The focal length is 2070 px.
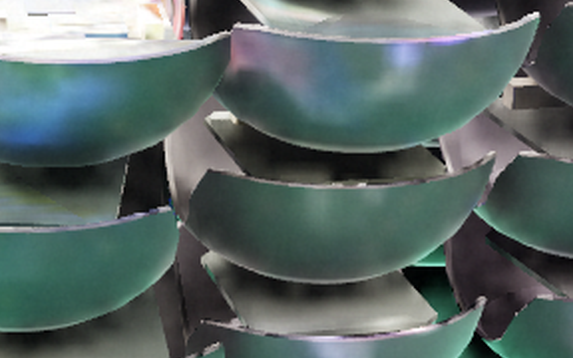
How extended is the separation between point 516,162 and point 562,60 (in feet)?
0.081

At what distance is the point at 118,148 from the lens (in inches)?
16.04

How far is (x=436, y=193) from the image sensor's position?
1.440ft

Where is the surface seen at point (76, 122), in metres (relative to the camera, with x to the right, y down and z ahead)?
(-0.040, -0.011, 0.395)

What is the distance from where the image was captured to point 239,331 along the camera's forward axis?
1.458 ft

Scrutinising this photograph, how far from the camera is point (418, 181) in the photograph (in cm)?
43.4

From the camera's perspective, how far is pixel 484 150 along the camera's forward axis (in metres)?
0.514

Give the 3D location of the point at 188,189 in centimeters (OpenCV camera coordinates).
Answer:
(-2.3, 0.3, 48.2)

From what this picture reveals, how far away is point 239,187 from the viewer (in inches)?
17.07

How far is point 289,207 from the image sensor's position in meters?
0.432

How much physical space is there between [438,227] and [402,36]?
1.85 inches

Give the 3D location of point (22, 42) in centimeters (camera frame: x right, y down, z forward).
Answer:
(-5.0, -2.6, 39.4)

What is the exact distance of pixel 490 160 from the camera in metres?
0.450

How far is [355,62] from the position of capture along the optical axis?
1.342 feet

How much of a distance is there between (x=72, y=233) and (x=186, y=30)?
16.2cm
